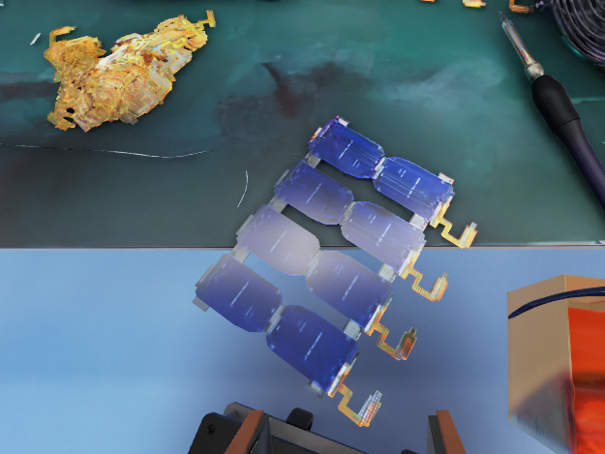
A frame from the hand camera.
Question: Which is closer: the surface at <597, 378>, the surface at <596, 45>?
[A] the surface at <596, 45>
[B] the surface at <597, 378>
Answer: A

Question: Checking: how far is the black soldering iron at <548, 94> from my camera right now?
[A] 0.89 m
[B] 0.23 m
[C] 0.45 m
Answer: B

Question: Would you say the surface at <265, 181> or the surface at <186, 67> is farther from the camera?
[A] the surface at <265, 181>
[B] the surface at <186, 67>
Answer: B

